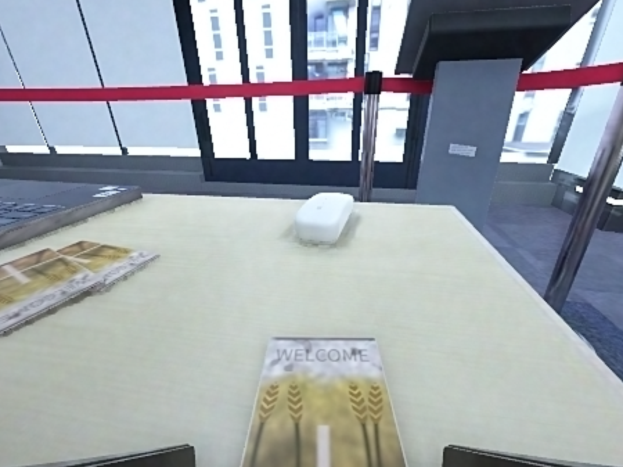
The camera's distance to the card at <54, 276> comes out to 18.2 centimetres.
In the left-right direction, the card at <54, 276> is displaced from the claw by 17.9 centimetres left.
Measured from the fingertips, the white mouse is 16.8 centimetres away.
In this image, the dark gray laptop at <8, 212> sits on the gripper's left.
